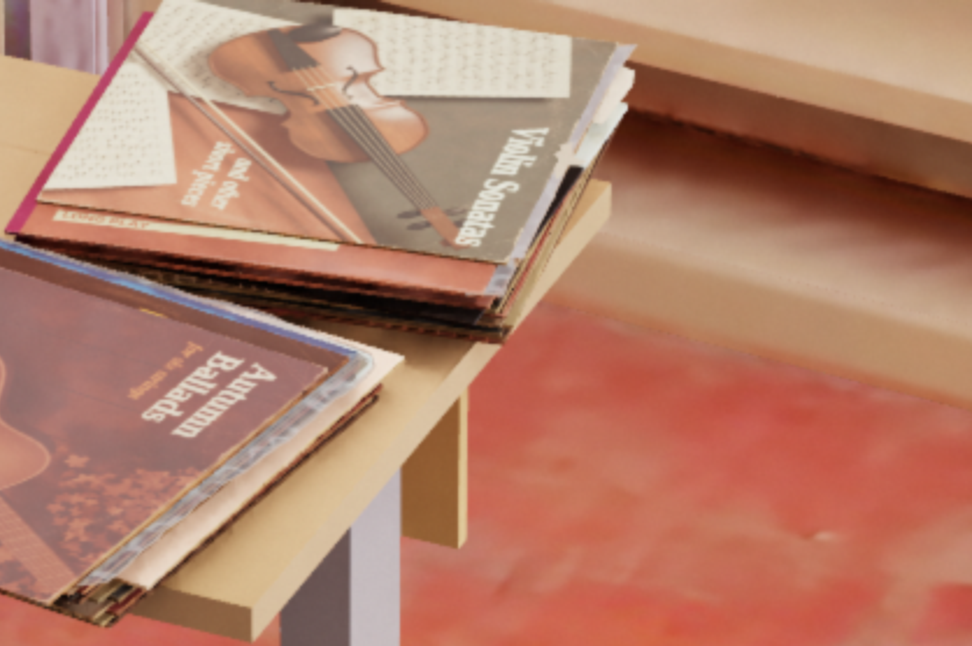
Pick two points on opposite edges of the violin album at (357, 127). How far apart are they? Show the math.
Actual span ≈ 31.8 cm
Edge pixels: (102, 93), (573, 156)
Apparent span = √((573 − 102)² + (156 − 93)²) = 475 px
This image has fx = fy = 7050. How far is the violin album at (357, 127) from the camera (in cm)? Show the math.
Depth = focal length × actual span / apparent span = 7050 × 31.8 / 475 = 472.0 cm
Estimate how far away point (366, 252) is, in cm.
446.8
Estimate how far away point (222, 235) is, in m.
4.484
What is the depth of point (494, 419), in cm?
587.8
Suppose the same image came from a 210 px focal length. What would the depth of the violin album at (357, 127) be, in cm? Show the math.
Depth = focal length × actual span / apparent span = 210 × 31.8 / 475 = 14.1 cm
